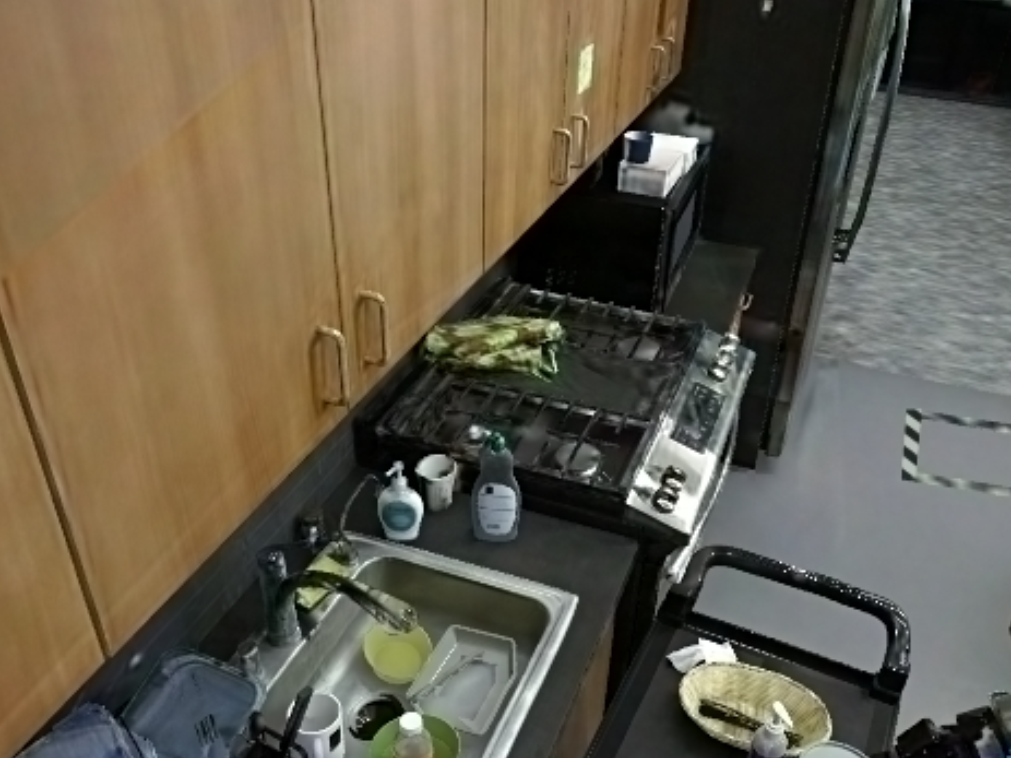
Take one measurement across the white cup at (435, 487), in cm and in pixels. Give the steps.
True size ≈ 11.2 cm
Edge pixels: (435, 454), (435, 511)
Apparent size = 511 - 454 = 57 px
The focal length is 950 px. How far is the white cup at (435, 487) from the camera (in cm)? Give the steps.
Distance from the camera = focal length × true size / apparent size = 950 × 11.2 / 57 = 186.7 cm
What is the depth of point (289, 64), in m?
0.944
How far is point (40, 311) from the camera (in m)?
0.716
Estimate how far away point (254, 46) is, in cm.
88.6
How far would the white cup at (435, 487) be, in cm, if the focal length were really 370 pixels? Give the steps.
Distance from the camera = focal length × true size / apparent size = 370 × 11.2 / 57 = 72.7 cm
